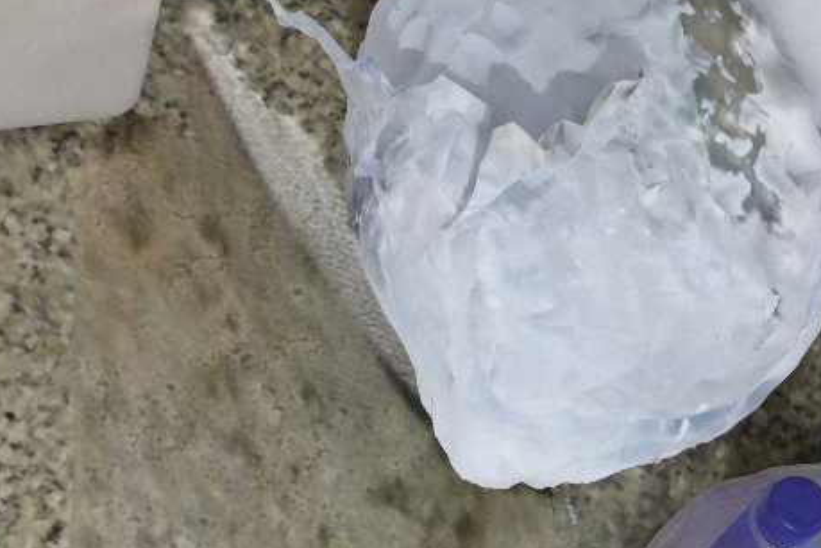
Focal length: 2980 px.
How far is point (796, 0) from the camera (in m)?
1.357
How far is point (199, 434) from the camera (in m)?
1.384
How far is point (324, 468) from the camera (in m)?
1.399
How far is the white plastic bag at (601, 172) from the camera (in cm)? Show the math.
Physical size ≈ 22.1 cm
Edge pixels: (361, 262), (810, 95)
Size in the image = √((810 − 361)² + (262 − 95)²) = 479 px
Distance from the camera = focal length × physical size ÷ size in the image = 2980 × 22.1 ÷ 479 = 137.5 cm
